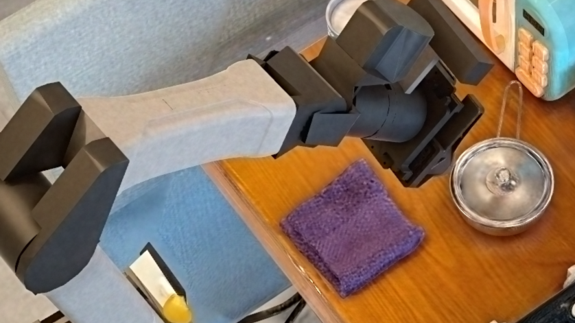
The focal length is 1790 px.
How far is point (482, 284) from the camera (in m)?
1.682
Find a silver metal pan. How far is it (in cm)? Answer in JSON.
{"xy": [482, 227], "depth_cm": 169.6}
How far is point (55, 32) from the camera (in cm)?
175.1
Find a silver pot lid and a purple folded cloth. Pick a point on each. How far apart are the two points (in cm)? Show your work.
Silver pot lid: at (498, 190), depth ~ 169.8 cm
Purple folded cloth: at (358, 204), depth ~ 172.5 cm
Gap across the image ~ 13.4 cm
Depth gap = 172.5 - 169.8 = 2.7 cm
Straight-line distance = sqrt(gap across the image**2 + depth gap**2) = sqrt(13.4**2 + 2.7**2) = 13.7 cm
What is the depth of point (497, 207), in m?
1.691
